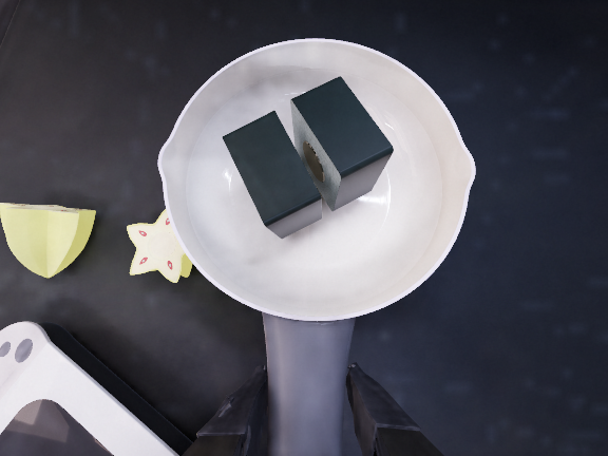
Please report the distance between the lens and the dark rectangular block located at column 252, row 148. Answer in cm. Tell me briefly. Answer: About 8.8 cm from the camera.
Compare the depth of the spot at pixel column 348, row 249 and the pale yellow starfruit located at column 32, row 234. Which is farther? Answer in a sentence. Answer: The pale yellow starfruit located at column 32, row 234 lies farther out.
Estimate the distance from the camera to the spot at pixel column 346, row 139. Answer in cm. Tell me briefly. Answer: The depth is 8.8 cm.
Is the spot at pixel column 506, row 287 out past 30 cm from the camera? Answer: No.
Which is the far one, the spot at pixel column 388, row 425 or the spot at pixel column 288, row 97? Tell me briefly. Answer: Looks like the spot at pixel column 288, row 97.
